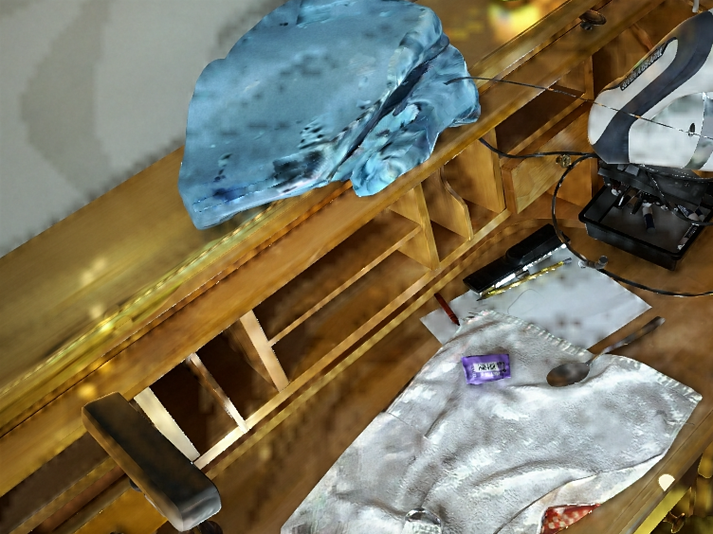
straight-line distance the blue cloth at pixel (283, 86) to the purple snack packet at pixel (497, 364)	20.2 inches.
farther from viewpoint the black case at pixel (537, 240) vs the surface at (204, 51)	The black case at pixel (537, 240).
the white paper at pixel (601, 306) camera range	41.5 inches.
